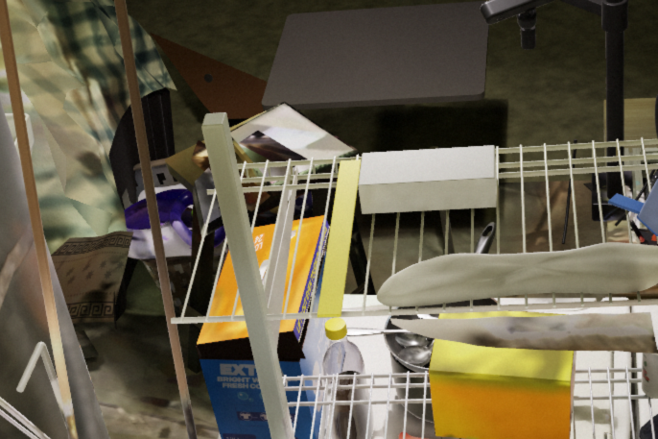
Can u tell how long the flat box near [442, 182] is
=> The object referred to as the flat box near [442, 182] is roughly 0.16 meters long.
